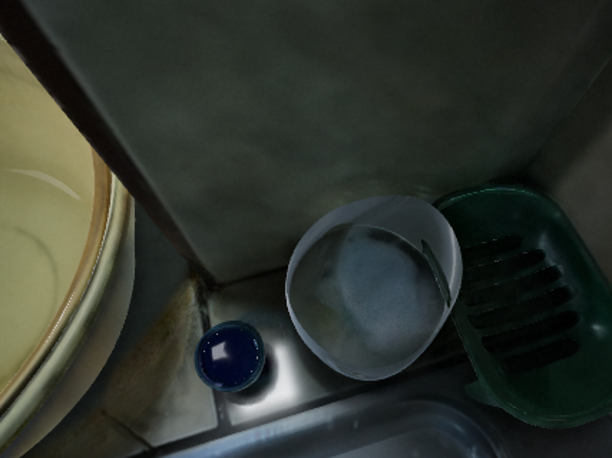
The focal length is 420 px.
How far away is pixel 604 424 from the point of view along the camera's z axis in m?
0.261

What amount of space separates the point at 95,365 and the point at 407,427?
0.662ft

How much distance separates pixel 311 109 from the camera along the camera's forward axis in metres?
0.180

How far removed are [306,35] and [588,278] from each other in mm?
234

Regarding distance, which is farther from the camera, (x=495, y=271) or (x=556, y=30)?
(x=495, y=271)

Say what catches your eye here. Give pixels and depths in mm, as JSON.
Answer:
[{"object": "translucent container", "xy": [391, 312], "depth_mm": 263}, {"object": "round basin", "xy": [82, 334], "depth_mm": 190}, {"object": "green slotted container", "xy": [533, 402], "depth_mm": 238}, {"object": "small blue cup", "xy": [237, 365], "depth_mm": 257}]

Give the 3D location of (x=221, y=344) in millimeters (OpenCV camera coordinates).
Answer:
(-52, 71, 263)

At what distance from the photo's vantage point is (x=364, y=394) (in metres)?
0.277

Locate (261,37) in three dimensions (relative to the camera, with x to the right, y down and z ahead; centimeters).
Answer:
(-1.5, -6.5, 14.3)

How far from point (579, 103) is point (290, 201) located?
0.580 feet

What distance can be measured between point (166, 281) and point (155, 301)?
0.016 m

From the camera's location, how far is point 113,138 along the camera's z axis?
165 mm

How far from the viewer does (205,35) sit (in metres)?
0.137

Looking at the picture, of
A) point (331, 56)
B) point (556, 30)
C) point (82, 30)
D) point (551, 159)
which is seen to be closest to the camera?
point (82, 30)

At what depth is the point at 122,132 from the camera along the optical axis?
16.4cm

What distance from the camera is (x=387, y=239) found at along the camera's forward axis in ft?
0.939

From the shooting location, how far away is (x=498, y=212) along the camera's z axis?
29.6 cm

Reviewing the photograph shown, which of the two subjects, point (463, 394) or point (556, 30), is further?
point (463, 394)
